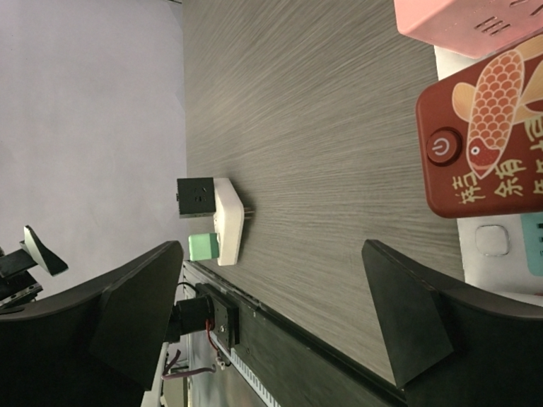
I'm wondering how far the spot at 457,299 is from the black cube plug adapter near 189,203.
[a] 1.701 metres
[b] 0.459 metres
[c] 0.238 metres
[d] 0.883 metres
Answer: b
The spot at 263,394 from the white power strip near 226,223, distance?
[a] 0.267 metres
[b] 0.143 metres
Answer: a
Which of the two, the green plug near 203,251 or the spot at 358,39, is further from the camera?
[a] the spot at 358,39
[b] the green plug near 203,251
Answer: b
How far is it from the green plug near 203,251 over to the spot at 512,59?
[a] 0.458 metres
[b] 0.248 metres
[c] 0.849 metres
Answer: a
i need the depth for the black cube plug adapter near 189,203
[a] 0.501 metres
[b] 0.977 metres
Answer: a
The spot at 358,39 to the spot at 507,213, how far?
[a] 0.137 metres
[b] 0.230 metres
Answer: b
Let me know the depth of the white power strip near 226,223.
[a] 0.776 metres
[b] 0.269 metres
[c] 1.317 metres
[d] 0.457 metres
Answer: d
